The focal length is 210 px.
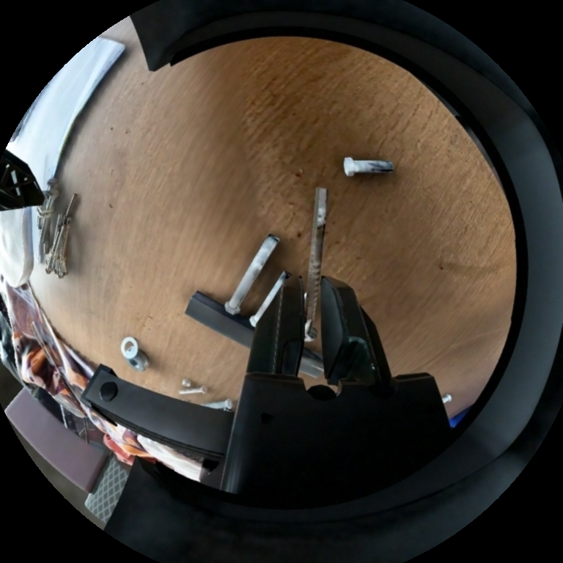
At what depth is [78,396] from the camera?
24.6cm

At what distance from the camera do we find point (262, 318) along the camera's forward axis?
74mm

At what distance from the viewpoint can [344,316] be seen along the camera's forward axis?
6.5cm

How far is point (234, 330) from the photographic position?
0.487 ft

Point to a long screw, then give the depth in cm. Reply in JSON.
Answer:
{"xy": [312, 291], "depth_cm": 10.7}

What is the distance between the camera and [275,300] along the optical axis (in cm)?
8.2

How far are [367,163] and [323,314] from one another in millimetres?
91

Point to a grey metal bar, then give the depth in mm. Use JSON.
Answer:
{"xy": [237, 333], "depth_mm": 149}

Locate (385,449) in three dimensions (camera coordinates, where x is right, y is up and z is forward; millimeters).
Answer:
(14, -23, 20)

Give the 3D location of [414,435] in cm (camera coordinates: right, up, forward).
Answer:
(1.9, -2.2, 2.0)

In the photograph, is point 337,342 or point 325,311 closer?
point 337,342

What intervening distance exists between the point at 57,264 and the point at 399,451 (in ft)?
0.920

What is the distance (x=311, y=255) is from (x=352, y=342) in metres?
0.053

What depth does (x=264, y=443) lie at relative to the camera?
2.2 centimetres

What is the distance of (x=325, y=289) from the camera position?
0.313 ft

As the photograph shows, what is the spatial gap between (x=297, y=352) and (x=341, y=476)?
0.140 feet

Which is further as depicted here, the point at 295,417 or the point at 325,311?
the point at 325,311

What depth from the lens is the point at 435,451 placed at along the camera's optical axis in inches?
0.33

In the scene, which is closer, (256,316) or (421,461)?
(421,461)
